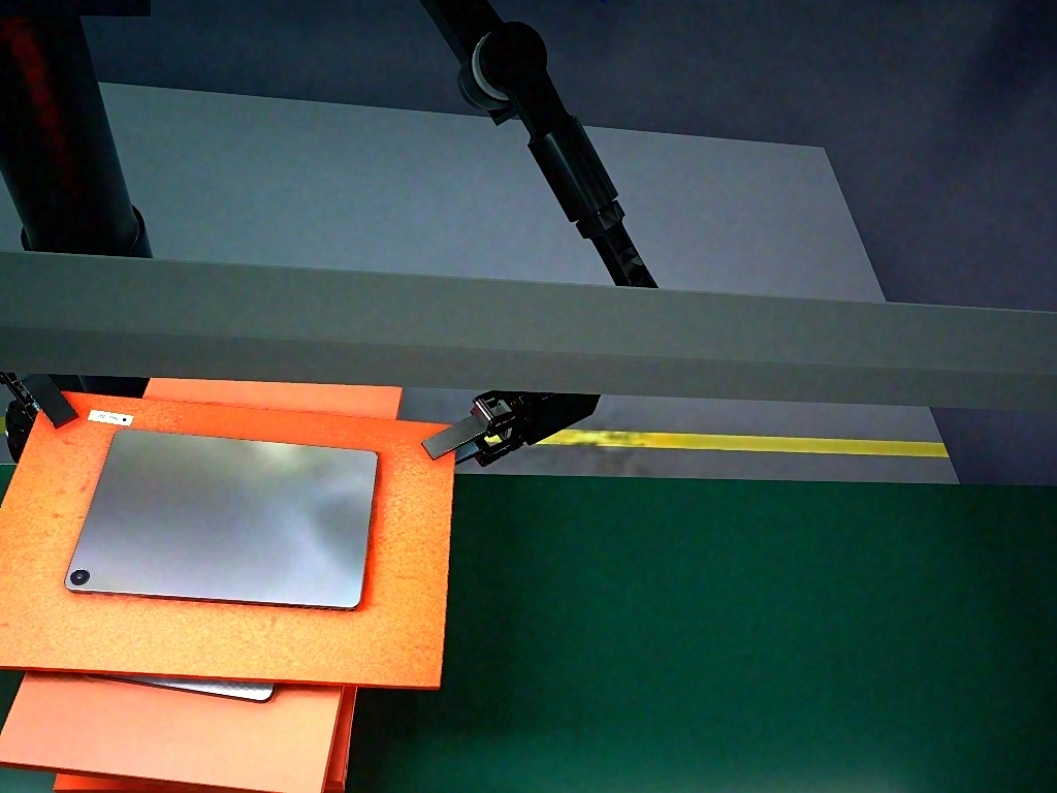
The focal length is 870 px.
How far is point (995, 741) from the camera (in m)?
1.076
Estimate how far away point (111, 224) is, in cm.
114.9
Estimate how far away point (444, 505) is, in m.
0.861
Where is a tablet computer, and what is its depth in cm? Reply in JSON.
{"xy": [257, 540], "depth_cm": 79.7}
